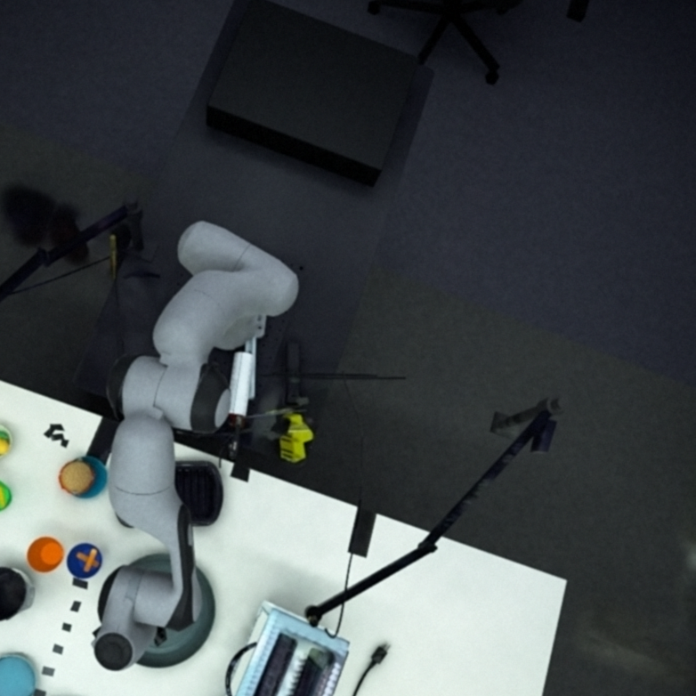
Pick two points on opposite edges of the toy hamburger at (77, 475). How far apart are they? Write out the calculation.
Real size: about 8.4 cm
Opposite edges: (64, 489), (88, 464)
Size in pixels = sqrt((88 - 64)^2 + (489 - 464)^2) = 35 px
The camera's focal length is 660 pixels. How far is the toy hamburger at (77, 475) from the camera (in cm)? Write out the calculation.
Depth = focal length * real size / size in pixels = 660 * 8.4 / 35 = 158.4 cm
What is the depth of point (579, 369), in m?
2.638
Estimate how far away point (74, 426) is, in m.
1.602
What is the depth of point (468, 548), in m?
1.648
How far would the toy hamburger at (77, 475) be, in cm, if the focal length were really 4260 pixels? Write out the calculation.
Depth = focal length * real size / size in pixels = 4260 * 8.4 / 35 = 1022.4 cm
